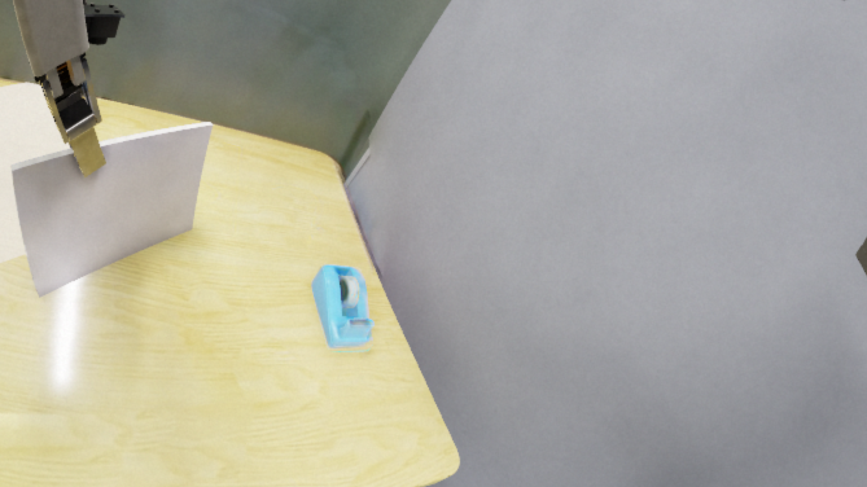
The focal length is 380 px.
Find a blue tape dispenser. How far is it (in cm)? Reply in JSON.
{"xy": [354, 332], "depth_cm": 39.7}
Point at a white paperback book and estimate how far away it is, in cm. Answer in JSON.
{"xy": [119, 209], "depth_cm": 27.3}
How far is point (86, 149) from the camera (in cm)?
19.8
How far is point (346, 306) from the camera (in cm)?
42.3
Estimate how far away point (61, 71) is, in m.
0.136
